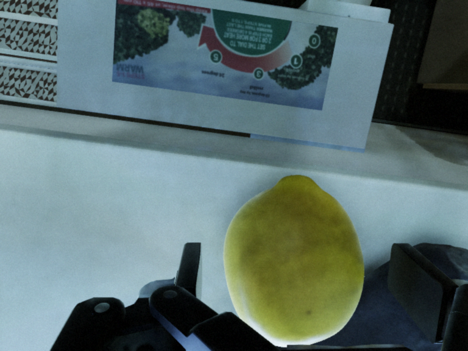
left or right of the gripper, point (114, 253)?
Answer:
left
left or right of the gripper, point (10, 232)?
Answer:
left
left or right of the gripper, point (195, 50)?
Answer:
left
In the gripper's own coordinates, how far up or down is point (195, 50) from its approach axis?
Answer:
10.0 centimetres up
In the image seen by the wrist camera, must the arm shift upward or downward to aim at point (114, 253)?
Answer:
down
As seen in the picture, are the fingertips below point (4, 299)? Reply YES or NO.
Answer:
NO
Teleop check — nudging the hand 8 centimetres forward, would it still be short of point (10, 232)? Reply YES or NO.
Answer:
NO
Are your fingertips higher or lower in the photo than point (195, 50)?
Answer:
lower
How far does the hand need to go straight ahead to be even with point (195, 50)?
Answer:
20.4 centimetres
